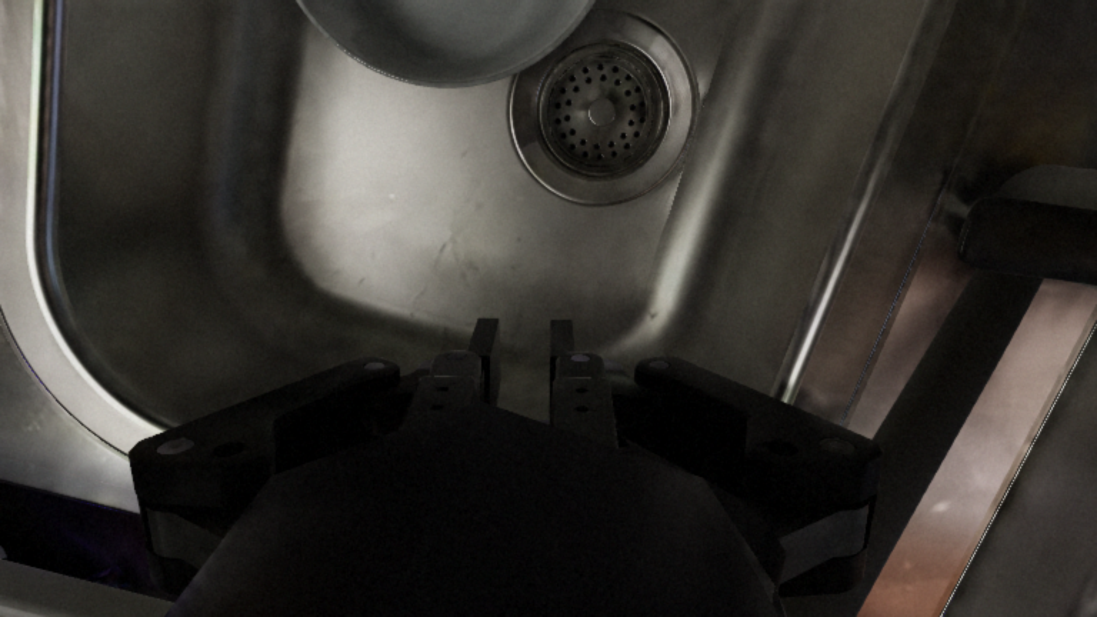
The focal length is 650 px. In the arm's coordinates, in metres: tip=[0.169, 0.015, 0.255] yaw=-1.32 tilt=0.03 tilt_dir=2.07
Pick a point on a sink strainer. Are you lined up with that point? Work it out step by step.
Sink strainer: at (584, 130)
Where the gripper would land: (549, 232)
Offset right in the image ≈ 0.023 m
Offset up in the image ≈ 0.065 m
Image right, in the arm's axes = (cos(yaw), sin(yaw)) = (cos(-1.32), sin(-1.32)) = (0.248, -0.969)
Image up, in the arm's axes = (-sin(yaw), cos(yaw)) = (0.969, 0.248)
Move = offset right × image right + offset up × image up = 0.023 × (0.248, -0.969) + 0.065 × (0.969, 0.248) = (0.069, -0.006) m
Goal = tip + move = (0.169, 0.015) + (0.069, -0.006) = (0.238, 0.009) m
Distance to move = √(0.069² + (-0.006)²) = 0.069 m
Lined up (within 0.02 m)? 0.069 ≥ 0.02, so no
